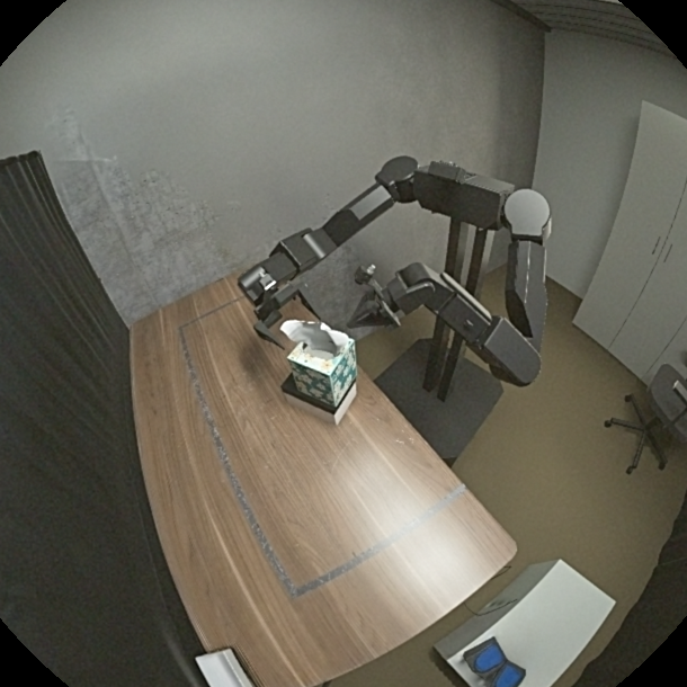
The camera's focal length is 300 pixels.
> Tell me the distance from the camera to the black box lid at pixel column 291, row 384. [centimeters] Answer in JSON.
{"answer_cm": 77.6}
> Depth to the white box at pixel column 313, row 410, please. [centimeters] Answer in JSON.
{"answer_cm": 77.9}
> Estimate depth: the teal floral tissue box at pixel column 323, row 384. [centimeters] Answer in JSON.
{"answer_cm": 66.7}
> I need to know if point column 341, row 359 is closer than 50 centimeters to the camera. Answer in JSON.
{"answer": false}
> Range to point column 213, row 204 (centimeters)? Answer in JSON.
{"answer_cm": 110.9}
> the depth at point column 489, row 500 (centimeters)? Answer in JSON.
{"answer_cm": 131.2}
